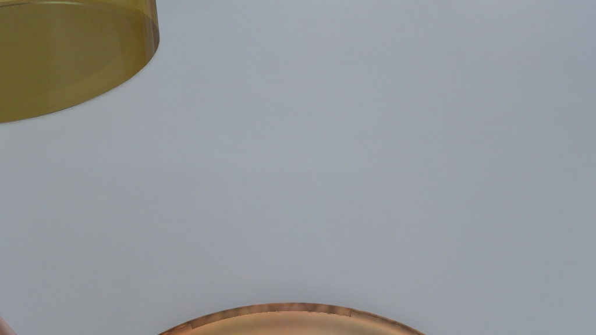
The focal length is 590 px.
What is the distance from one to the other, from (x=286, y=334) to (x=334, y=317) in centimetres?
1.0

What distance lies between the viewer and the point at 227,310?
0.376 feet

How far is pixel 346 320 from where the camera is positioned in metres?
0.12

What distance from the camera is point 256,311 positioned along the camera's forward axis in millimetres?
115

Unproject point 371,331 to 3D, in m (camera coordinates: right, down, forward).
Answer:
(0.014, 0.032, 0.113)

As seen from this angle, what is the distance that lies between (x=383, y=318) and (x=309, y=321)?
15mm

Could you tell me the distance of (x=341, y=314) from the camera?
0.12m

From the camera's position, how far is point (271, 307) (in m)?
0.12

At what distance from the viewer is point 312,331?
11.7cm

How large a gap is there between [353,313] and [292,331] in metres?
0.01

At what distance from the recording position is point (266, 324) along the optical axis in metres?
0.12

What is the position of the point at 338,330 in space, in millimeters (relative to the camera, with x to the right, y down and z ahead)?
(8, 32, 116)

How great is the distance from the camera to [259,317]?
0.379ft

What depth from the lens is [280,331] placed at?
4.61 inches

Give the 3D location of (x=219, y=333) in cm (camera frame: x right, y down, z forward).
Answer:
(-1.5, 3.2, 11.4)
